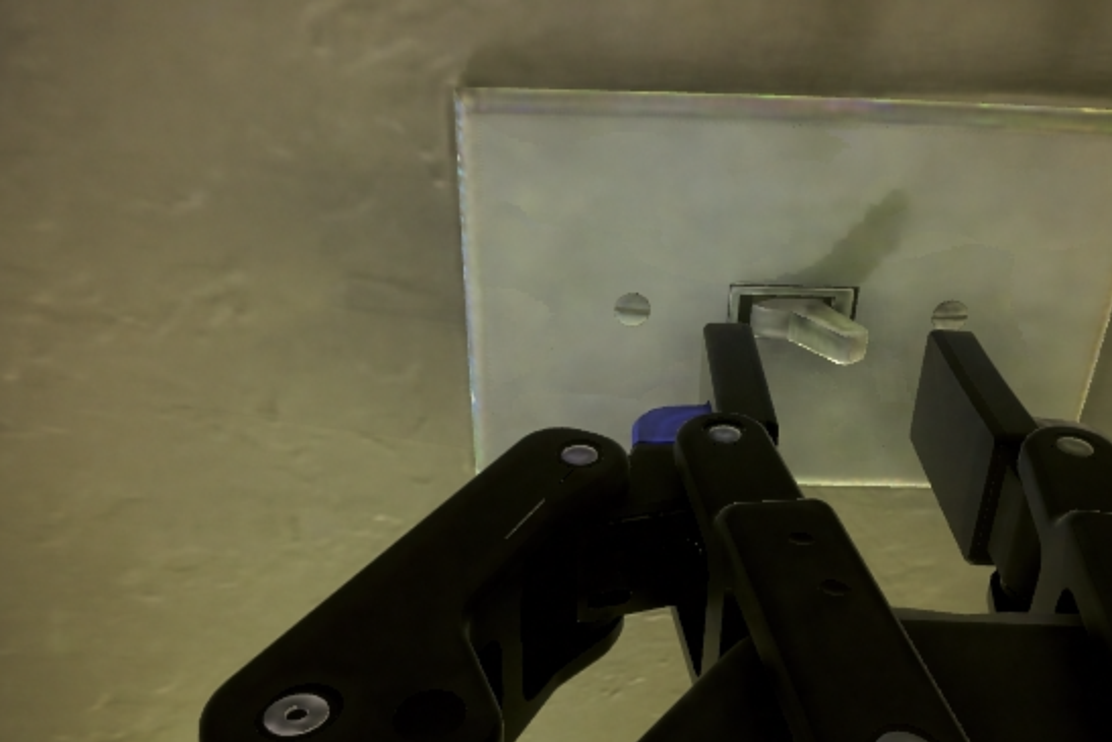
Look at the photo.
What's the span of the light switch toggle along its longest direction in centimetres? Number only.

2.3

